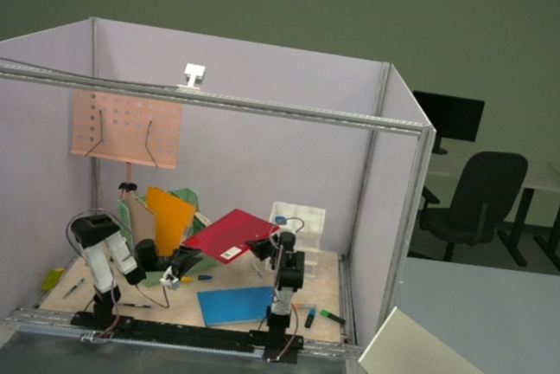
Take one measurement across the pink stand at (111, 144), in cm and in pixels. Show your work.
Physical size ≈ 41.1 cm
Endpoints: (72, 141), (177, 151)
Apparent size = √((177 - 72)² + (151 - 141)²) = 105 px
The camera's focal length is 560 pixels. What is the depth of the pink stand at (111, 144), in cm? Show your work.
Depth = focal length · physical size / apparent size = 560 · 41.1 / 105 = 219.2 cm
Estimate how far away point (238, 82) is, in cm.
245.3
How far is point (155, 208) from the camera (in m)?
2.317
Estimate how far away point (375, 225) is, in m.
2.200
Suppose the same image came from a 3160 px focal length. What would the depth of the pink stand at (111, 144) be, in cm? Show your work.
Depth = focal length · physical size / apparent size = 3160 · 41.1 / 105 = 1236.9 cm
